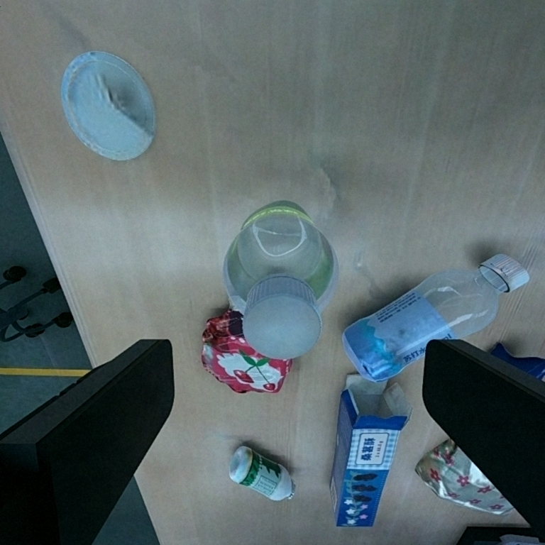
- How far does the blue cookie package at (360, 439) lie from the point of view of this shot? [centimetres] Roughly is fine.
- around 28 cm
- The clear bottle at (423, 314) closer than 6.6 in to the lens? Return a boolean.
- false
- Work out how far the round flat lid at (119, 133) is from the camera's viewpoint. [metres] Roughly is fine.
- around 0.20 m
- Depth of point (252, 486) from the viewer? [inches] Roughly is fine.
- around 13 in
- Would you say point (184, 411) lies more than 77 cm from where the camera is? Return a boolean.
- false
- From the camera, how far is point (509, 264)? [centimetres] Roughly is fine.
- around 20 cm
